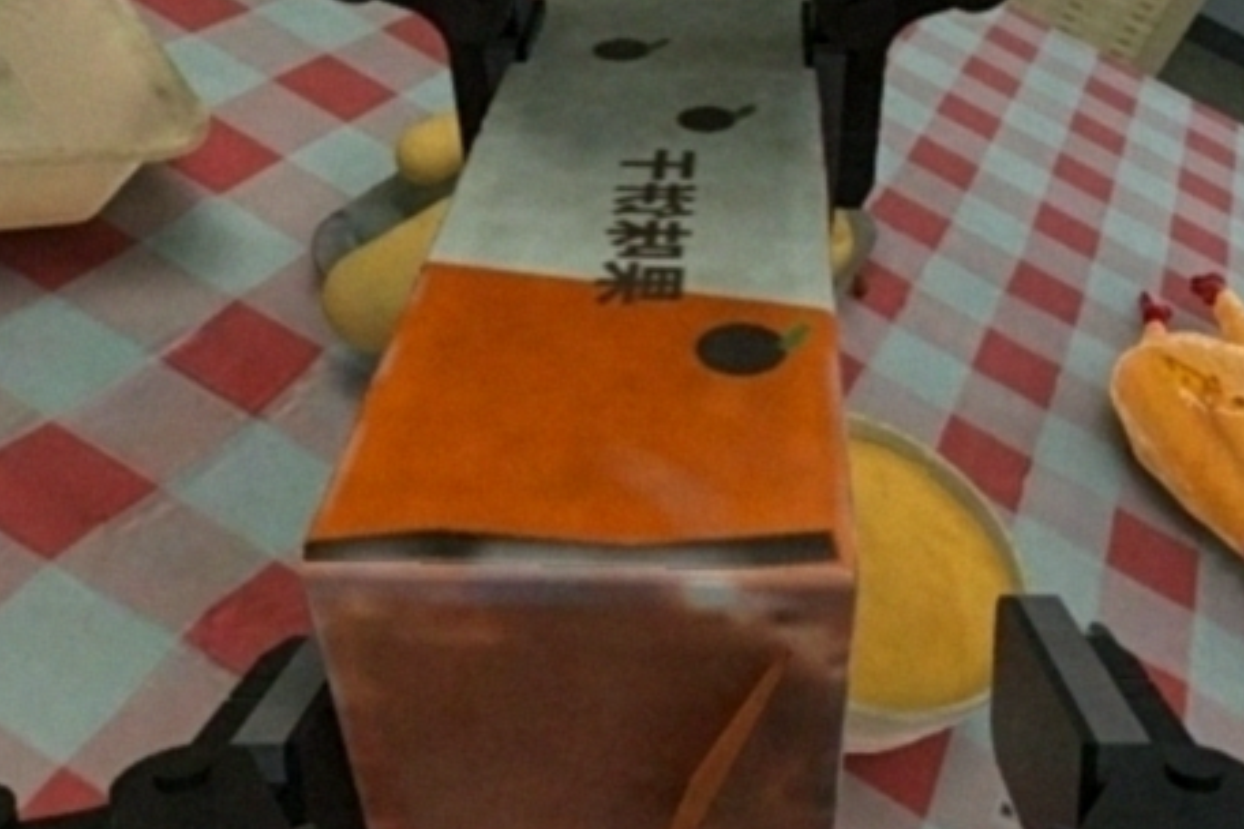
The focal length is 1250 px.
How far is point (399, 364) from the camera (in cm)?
13.4
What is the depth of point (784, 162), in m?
0.173
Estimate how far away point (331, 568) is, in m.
0.110
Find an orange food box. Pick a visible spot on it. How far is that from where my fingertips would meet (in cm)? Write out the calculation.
Where the fingertips would meet: pixel (700, 660), depth ≈ 15.8 cm
Orange food box: pixel (642, 516), depth ≈ 11.5 cm
Forward = object depth - fingertip depth = 11.5 - 15.8 = -4.3 cm
Right of the fingertips ≈ -0.4 cm
Down from the fingertips ≈ -2.5 cm
Total distance = √(forward² + right² + down²) = √((-4.3)² + (-0.4)² + (-2.5)²) = 5.0 cm
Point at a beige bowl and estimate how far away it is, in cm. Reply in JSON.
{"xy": [975, 500], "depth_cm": 41.3}
